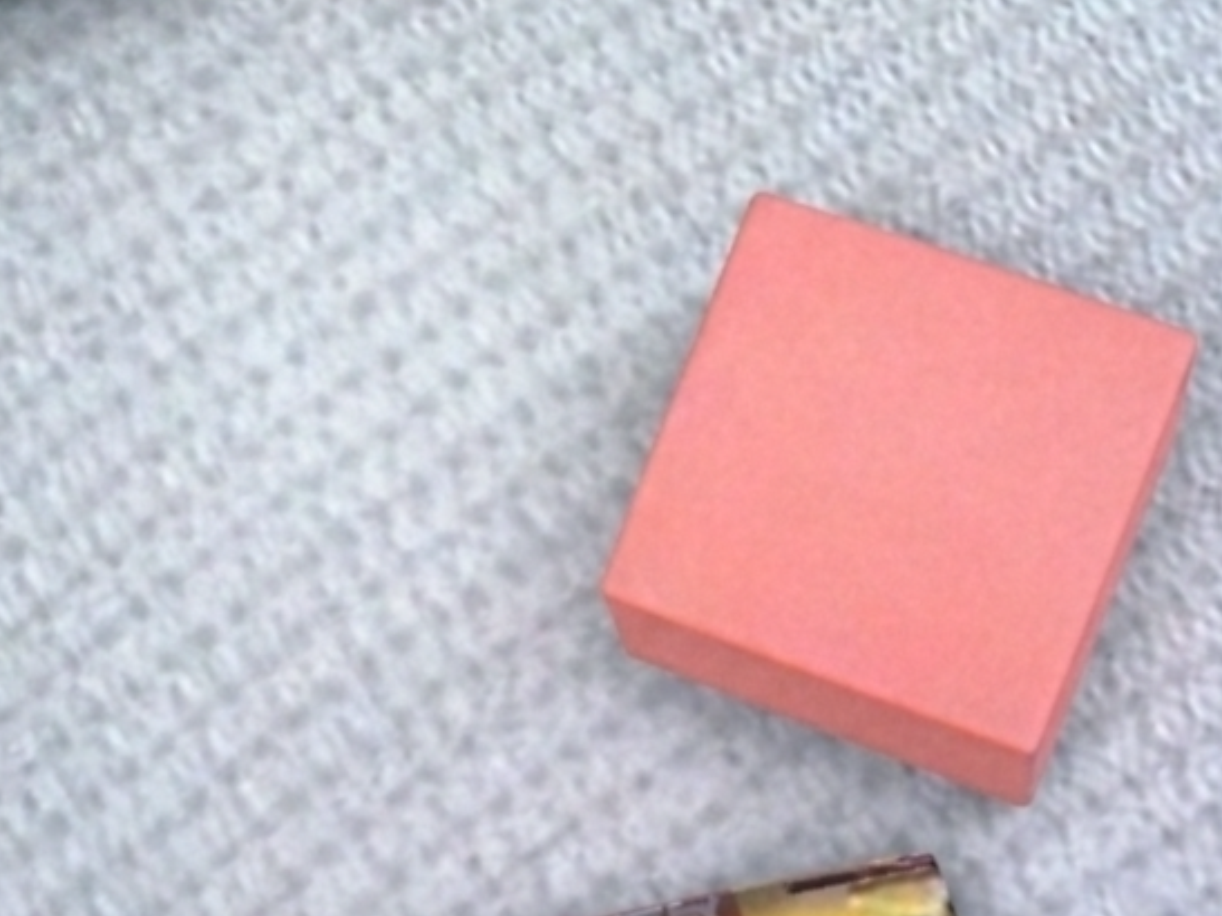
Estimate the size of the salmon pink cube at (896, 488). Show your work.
Physical size ≈ 7.6 cm
Edges: (670, 401), (1121, 575)
Apparent size = √((1121 - 670)² + (575 - 401)²) = 483 px
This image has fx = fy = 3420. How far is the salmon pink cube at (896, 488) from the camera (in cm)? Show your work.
Depth = focal length · physical size / apparent size = 3420 · 7.6 / 483 = 53.8 cm
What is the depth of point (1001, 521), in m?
0.530
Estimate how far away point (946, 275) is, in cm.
54.2
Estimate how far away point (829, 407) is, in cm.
54.0
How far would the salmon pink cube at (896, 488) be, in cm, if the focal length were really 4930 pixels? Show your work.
Depth = focal length · physical size / apparent size = 4930 · 7.6 / 483 = 77.6 cm
